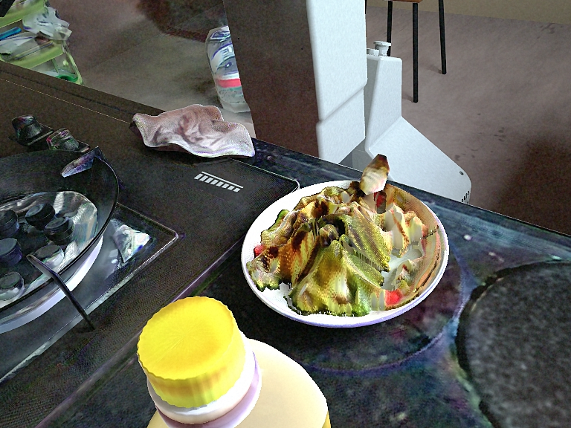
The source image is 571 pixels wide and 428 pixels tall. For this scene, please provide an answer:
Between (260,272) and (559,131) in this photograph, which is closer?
(260,272)

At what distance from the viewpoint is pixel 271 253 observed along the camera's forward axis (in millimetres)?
409

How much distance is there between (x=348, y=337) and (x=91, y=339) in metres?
0.207

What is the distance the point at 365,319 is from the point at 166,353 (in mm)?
238

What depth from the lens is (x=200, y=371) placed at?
0.418ft

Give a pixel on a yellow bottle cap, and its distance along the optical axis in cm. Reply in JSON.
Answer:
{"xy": [175, 354], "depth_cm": 13.3}

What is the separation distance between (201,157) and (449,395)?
0.377 meters

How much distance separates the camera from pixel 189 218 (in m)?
0.495

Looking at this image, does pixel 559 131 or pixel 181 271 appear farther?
pixel 559 131

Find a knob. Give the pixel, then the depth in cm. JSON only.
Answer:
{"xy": [25, 124], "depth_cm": 67.2}

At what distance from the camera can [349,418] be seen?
325 millimetres

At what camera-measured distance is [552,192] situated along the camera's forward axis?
5.232ft

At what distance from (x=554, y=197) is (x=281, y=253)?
1.466m

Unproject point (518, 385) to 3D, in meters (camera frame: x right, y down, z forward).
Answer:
(0.157, 0.116, 0.326)

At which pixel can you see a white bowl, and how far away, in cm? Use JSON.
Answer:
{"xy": [282, 206], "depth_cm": 46.5}

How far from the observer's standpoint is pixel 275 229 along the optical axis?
1.476 feet

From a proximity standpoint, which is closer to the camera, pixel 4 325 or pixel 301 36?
pixel 4 325

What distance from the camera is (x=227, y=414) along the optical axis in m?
0.141

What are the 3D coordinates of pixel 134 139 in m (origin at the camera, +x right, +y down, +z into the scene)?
(-0.198, -0.098, 0.636)

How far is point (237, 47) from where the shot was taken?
2.762ft
